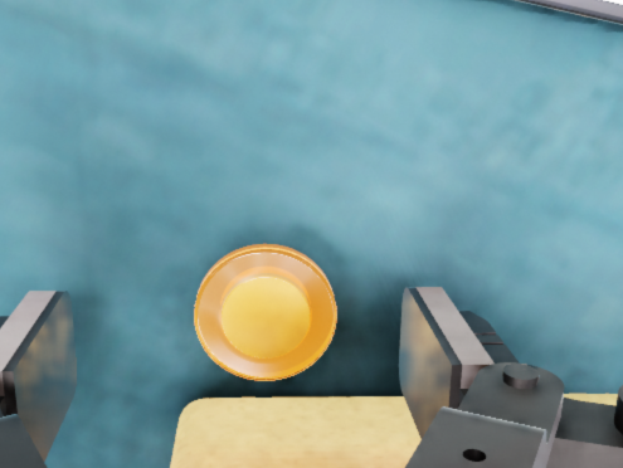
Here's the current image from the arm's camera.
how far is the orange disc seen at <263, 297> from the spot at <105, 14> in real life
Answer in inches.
2.4

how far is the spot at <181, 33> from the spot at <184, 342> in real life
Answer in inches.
2.5

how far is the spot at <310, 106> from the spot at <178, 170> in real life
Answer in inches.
1.1

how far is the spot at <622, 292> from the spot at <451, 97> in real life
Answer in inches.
2.3

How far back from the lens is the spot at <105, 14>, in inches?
5.8

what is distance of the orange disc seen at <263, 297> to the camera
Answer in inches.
6.3

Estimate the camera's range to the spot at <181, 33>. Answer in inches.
5.9

